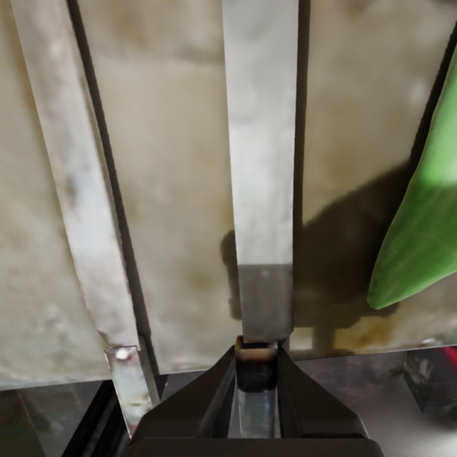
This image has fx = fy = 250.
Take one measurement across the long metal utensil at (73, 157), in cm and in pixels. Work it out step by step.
Actual size: about 2.8 cm
Edges: (50, 163), (103, 151)
Apparent size = sqrt((103 - 50)^2 + (163 - 151)^2) = 54 px
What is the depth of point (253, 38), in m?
0.089
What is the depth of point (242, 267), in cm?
12.1
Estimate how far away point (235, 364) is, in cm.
13.4
